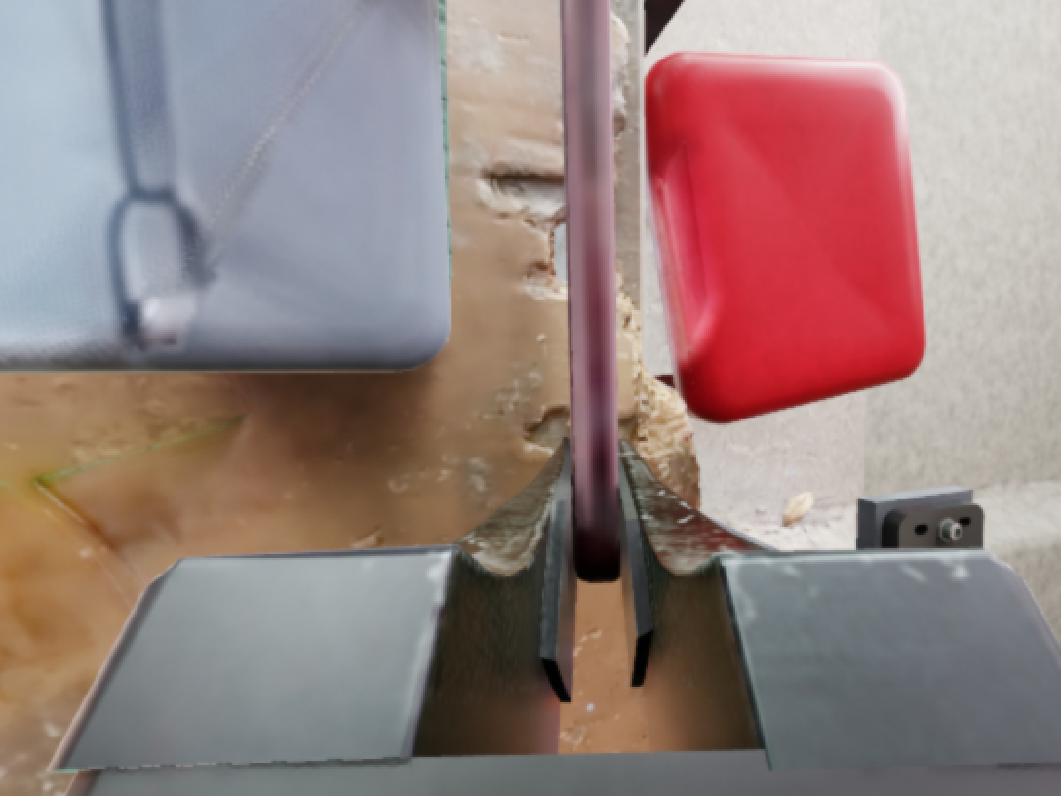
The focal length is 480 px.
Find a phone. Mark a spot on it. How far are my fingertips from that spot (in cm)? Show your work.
Where the fingertips would meet: pixel (593, 436), depth ≈ 14.2 cm
Phone: pixel (591, 439), depth ≈ 10.6 cm
Ahead = object depth − fingertip depth = 10.6 − 14.2 = -3.6 cm
Right of the fingertips ≈ 0.0 cm
Down from the fingertips ≈ -0.1 cm
Total distance = √(ahead² + right² + down²) = √((-3.6)² + 0.0² + (-0.1)²) = 3.6 cm
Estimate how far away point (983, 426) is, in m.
1.379
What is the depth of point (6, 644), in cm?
14.8
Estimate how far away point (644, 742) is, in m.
0.227
